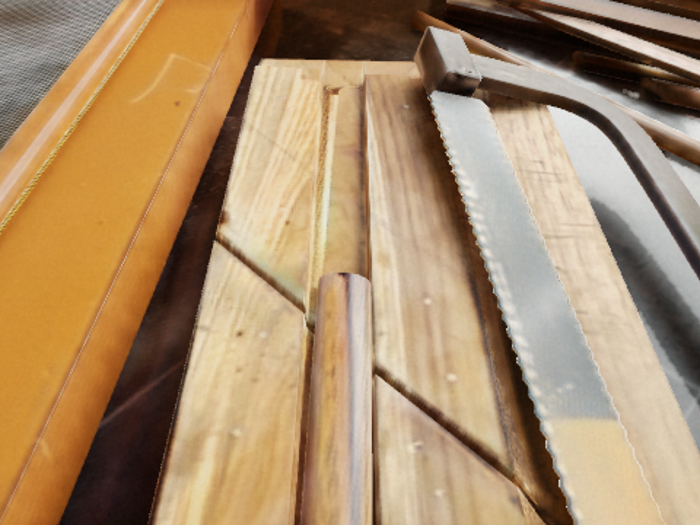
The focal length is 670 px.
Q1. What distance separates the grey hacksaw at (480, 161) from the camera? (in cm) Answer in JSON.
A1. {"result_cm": 26.5}

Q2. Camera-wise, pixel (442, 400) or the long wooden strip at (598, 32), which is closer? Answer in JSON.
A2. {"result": "pixel (442, 400)"}

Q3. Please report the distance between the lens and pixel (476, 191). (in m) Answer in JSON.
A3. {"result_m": 0.250}

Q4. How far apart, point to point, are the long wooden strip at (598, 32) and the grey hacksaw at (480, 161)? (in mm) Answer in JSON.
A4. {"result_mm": 215}

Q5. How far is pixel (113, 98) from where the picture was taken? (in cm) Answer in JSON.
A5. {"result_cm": 32.7}

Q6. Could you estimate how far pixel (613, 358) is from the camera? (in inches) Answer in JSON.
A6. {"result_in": 8.4}

